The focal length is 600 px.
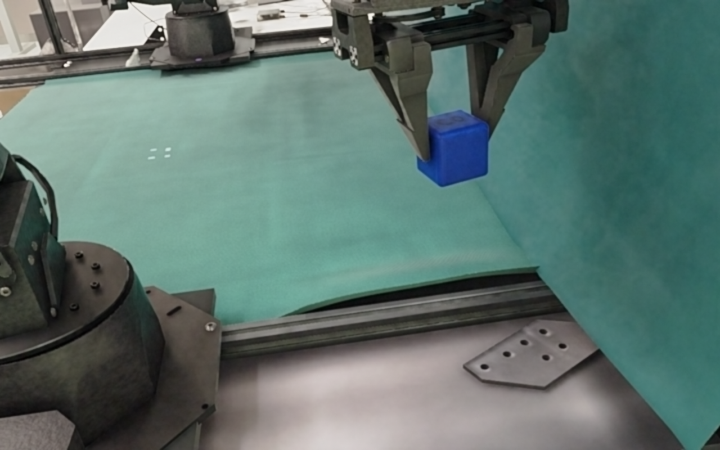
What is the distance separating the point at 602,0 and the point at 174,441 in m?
0.404

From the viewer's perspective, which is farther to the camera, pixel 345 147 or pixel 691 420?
pixel 345 147

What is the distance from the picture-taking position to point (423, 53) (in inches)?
14.20

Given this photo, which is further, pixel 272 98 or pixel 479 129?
pixel 272 98

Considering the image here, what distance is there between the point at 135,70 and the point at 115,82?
2.32 inches

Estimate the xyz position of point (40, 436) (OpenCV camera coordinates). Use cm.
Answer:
(-16.5, 11.0, 31.3)

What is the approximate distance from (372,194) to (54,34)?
3.207 feet

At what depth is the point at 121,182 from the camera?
0.752m

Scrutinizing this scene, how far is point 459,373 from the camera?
0.433 m

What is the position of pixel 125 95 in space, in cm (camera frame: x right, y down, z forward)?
(-41.6, -22.9, 106.8)

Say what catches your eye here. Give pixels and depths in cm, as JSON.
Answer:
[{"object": "blue block", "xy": [461, 148], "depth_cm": 41.5}, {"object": "plate", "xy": [527, 374], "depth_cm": 42.1}]

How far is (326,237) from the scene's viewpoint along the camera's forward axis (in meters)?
0.604

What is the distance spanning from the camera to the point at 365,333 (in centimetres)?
46.7

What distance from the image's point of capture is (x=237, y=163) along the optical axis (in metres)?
0.778

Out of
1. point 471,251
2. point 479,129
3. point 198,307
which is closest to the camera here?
point 479,129

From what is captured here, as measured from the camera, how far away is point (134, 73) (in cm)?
117.3

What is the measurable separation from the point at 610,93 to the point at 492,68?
0.087 meters

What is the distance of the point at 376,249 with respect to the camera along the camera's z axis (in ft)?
1.899
